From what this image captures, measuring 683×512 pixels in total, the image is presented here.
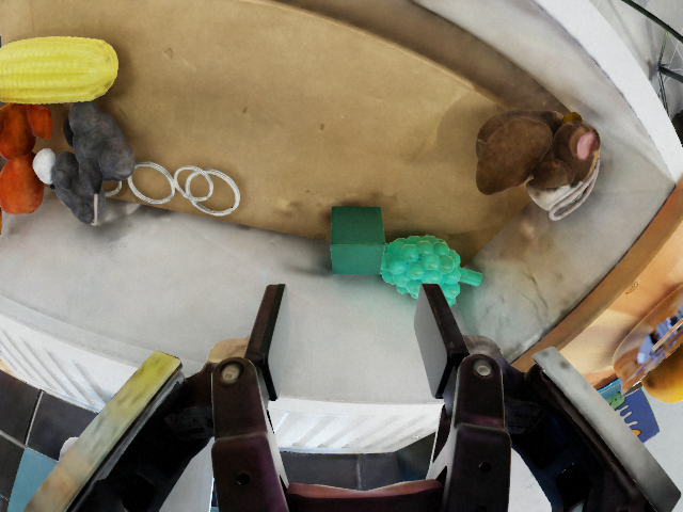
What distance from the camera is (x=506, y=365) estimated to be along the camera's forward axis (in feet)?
0.24

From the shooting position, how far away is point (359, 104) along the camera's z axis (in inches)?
4.86

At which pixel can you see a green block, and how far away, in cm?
(364, 251), 16.3 cm

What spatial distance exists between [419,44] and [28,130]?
19.3 cm

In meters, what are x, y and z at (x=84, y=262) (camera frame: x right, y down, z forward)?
(-0.133, 0.004, 0.119)

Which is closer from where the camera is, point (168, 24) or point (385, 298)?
point (168, 24)

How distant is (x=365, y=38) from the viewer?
9.7 cm

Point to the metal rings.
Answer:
[236,204]

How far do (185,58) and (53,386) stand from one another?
225mm

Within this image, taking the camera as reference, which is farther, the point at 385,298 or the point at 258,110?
the point at 385,298

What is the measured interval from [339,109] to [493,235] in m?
0.13

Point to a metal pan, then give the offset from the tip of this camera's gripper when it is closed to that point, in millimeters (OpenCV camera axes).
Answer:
(637, 351), offset (165, 39, -6)

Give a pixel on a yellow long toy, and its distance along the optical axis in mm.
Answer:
(58, 78), 68 mm

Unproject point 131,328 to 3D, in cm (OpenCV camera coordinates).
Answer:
(-9.3, 3.2, 11.0)

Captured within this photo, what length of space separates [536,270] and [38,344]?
260 millimetres

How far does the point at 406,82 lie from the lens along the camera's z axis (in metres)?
0.11

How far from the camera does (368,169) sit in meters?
0.15

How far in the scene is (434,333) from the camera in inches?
3.54

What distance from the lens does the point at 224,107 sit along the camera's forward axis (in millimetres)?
121

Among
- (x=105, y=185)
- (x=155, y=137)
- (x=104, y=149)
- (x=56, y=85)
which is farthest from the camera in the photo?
(x=105, y=185)

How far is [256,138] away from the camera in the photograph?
136mm

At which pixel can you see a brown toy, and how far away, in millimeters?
(553,155), 100 millimeters

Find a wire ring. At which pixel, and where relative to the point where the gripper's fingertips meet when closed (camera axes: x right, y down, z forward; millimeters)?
(137,165), offset (-117, -65, 22)
